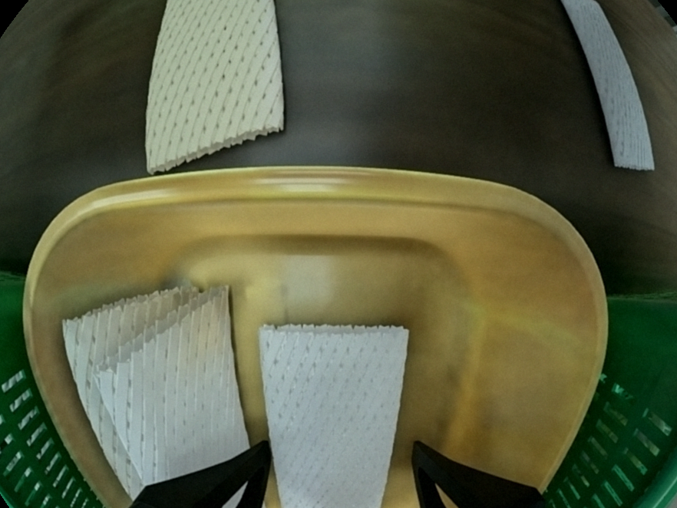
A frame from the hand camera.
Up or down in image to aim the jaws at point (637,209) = up
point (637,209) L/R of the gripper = right
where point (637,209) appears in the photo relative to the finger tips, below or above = above
